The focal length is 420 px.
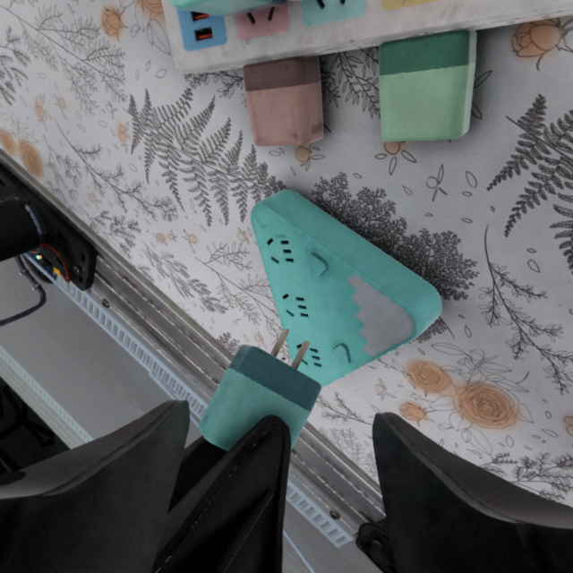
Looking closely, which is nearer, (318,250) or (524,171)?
(524,171)

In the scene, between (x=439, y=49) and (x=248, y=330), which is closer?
(x=439, y=49)

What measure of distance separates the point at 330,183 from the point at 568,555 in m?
0.249

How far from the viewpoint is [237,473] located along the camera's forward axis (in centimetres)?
17.5

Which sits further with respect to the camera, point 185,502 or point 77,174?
point 77,174

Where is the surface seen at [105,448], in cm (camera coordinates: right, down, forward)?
(-3.9, 3.5, 9.0)

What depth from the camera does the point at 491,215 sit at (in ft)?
0.766

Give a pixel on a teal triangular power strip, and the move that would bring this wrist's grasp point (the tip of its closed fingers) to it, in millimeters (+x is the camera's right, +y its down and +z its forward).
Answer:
(314,297), offset (21, -31, 141)

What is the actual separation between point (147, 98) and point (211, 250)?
0.130 m

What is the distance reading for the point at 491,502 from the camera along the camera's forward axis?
0.231ft

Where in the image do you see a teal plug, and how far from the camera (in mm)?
(254,375), 186 mm

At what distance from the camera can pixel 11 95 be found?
0.422 metres

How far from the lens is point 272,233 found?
279 mm

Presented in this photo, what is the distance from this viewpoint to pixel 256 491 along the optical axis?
0.584 feet

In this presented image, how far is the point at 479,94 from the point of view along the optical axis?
0.694ft

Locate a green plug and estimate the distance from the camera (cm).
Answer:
(432, 107), 19.9 cm

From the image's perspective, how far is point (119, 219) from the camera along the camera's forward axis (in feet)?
1.371

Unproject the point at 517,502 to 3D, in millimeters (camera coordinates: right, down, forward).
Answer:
(39, 37, 71)

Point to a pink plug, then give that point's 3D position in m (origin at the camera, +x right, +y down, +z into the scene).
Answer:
(292, 102), at (0.003, -0.103, 0.235)

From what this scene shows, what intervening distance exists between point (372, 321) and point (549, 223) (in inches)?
4.23

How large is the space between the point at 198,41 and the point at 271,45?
0.052 meters
